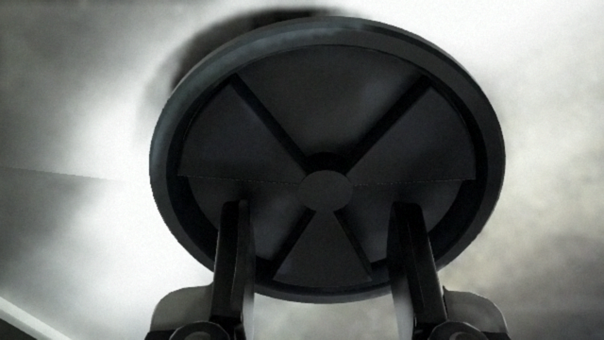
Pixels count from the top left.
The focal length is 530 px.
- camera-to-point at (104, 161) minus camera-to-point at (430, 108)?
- 2.4 cm
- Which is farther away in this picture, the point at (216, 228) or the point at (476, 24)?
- The point at (216, 228)
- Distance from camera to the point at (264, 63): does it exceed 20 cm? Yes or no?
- No
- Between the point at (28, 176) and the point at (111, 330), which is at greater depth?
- The point at (111, 330)
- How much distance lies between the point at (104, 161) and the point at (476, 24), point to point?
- 10.2 cm
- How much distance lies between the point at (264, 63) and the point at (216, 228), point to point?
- 5.5 cm
